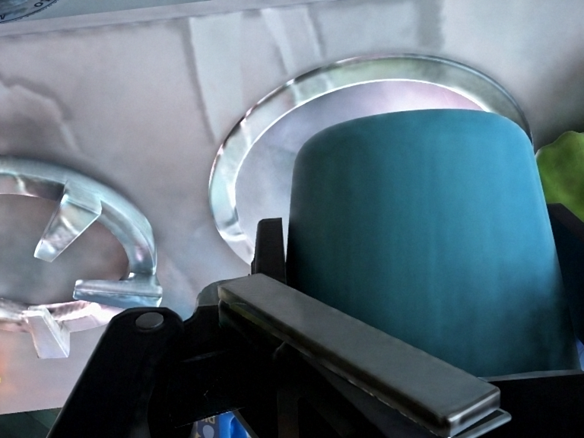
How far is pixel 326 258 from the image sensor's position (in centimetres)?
13.6

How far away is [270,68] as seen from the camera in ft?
0.870

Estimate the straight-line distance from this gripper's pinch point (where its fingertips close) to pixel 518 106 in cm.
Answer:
15.1

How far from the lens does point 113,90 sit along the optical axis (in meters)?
0.267

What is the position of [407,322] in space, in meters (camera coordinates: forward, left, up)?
(0.125, -0.023, -0.021)

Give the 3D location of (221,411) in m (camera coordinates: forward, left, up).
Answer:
(0.120, 0.014, -0.037)

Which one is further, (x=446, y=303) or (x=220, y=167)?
(x=220, y=167)

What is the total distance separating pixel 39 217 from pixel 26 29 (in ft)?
0.347

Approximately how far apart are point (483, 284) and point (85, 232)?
25.2cm

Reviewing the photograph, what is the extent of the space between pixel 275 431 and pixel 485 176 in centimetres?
6.7

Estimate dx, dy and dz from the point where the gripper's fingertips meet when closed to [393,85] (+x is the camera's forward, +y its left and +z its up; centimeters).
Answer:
(17.6, -2.6, 7.8)

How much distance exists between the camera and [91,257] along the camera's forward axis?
1.130ft

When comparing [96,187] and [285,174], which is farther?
[285,174]

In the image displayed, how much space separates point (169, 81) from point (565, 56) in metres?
0.173

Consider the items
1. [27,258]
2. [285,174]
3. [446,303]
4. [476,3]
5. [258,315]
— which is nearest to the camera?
[258,315]

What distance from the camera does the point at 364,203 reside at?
0.132 meters

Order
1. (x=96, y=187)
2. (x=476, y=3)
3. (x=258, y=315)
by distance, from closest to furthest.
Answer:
(x=258, y=315) < (x=476, y=3) < (x=96, y=187)

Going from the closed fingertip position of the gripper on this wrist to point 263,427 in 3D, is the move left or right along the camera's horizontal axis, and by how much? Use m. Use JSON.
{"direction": "left", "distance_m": 0.036}

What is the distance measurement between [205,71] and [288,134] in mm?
106

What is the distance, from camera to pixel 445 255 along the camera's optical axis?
12.6 cm

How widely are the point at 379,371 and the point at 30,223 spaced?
282 millimetres

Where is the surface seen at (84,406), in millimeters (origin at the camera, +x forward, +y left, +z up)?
(93, 31, -28)

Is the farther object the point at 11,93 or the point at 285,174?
the point at 285,174

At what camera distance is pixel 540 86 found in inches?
11.21

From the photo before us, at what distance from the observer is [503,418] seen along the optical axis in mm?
74

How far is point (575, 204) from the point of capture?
0.295 metres

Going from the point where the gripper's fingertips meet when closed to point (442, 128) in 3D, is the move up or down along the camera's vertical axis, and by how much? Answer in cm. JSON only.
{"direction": "up", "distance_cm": 2.2}
